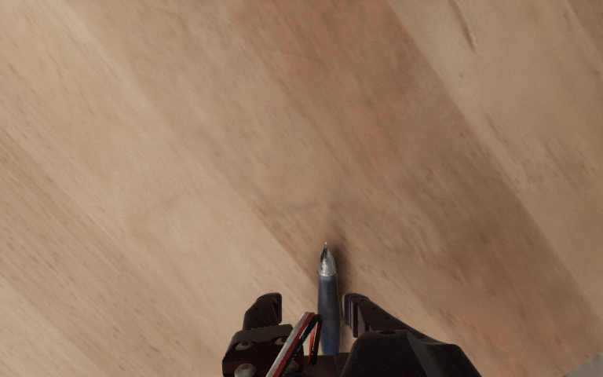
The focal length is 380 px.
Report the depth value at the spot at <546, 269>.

~8.2 in

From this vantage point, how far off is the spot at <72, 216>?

~8.3 in

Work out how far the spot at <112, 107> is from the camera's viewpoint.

~7.7 in

